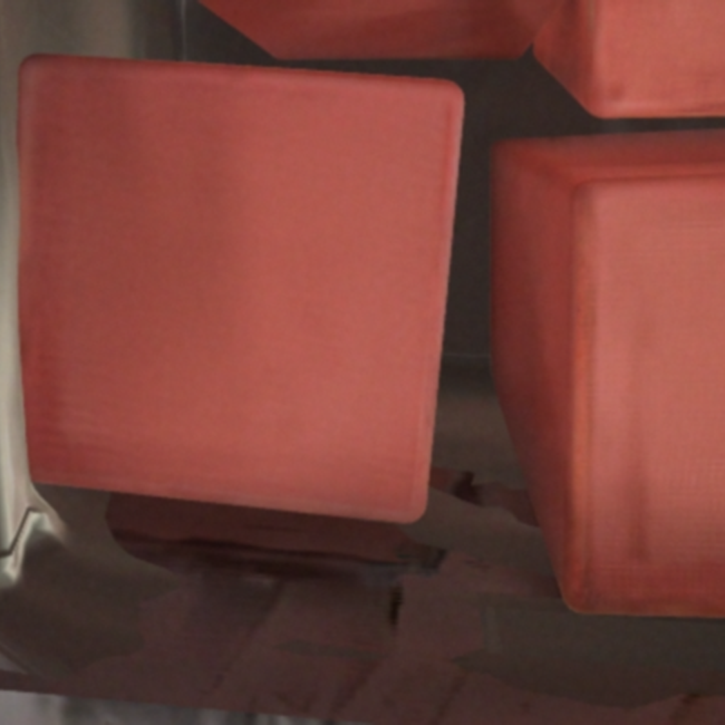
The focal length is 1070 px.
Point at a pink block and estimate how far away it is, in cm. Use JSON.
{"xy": [154, 274], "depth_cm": 21.6}
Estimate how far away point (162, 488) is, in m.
0.22
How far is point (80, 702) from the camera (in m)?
0.18
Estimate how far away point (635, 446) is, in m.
0.21
